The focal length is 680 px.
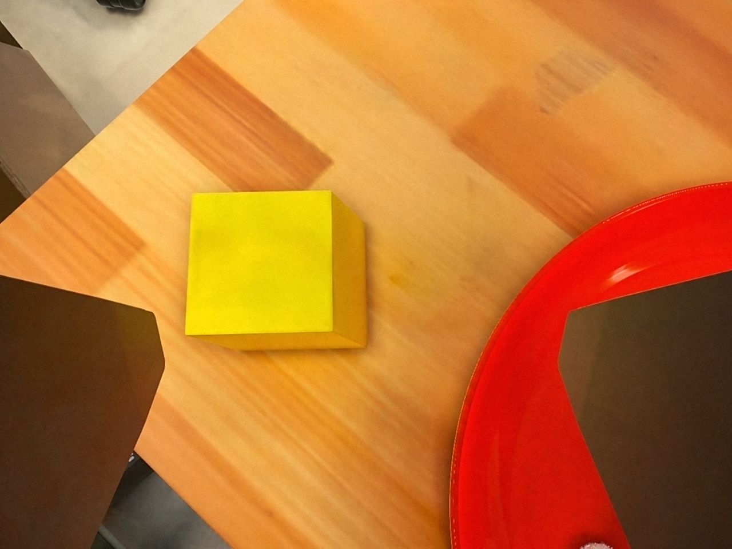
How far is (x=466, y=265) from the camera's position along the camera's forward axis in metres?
0.211

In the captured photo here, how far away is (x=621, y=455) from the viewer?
0.088m

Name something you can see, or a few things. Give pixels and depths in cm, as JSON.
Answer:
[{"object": "yellow block", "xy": [315, 269], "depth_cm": 18.2}]

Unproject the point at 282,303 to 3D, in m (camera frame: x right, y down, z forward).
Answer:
(-0.022, 0.008, 0.180)

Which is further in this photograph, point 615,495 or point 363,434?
point 363,434

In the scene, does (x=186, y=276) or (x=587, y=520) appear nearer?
(x=587, y=520)

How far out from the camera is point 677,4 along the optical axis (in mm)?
237

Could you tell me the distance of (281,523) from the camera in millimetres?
189

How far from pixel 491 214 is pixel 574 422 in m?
0.068

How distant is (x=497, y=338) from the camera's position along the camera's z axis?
0.182m

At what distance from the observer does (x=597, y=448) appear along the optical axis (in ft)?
0.318

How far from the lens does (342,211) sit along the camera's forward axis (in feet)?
0.640

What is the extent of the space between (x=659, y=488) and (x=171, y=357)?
154 mm

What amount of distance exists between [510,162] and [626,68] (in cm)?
5.4

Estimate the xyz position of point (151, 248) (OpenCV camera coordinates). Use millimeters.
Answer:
(-67, -8, 212)

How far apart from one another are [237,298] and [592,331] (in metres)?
0.106

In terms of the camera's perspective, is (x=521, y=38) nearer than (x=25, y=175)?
Yes

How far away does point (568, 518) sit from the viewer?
18.6cm
